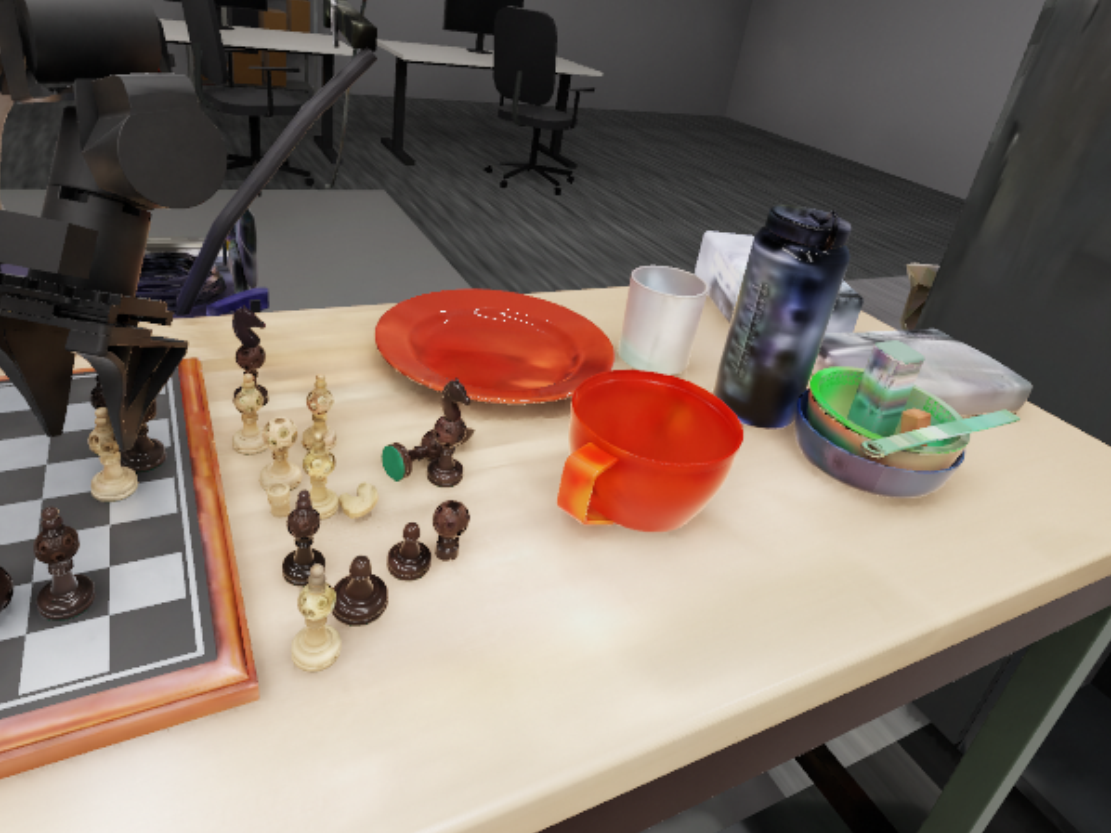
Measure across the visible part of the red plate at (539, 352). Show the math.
Physical size ≈ 25.4 cm
Opposite edges: (375, 331), (614, 361)
Size in the image = √((614 − 375)² + (361 − 331)²) = 241 px
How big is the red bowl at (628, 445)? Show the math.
Physical size ≈ 12.7 cm
Opposite edges: (568, 440), (733, 464)
Size in the image = √((733 − 568)² + (464 − 440)²) = 167 px
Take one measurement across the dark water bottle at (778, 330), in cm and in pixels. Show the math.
Physical size ≈ 19.1 cm
Opposite edges: (752, 427), (802, 243)
Size in the image = √((802 − 752)² + (427 − 243)²) = 191 px
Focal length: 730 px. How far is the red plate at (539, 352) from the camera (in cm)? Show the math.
Distance from the camera = focal length × physical size / size in the image = 730 × 25.4 / 241 = 76.9 cm
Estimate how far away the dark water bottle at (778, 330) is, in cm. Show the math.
Distance from the camera = focal length × physical size / size in the image = 730 × 19.1 / 191 = 73.0 cm
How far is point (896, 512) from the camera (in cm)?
64.1
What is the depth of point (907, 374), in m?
0.678
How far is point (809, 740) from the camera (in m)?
0.548
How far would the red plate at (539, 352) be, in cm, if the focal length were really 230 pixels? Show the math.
Distance from the camera = focal length × physical size / size in the image = 230 × 25.4 / 241 = 24.2 cm
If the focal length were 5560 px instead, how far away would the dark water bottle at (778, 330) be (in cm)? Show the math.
Distance from the camera = focal length × physical size / size in the image = 5560 × 19.1 / 191 = 556.0 cm
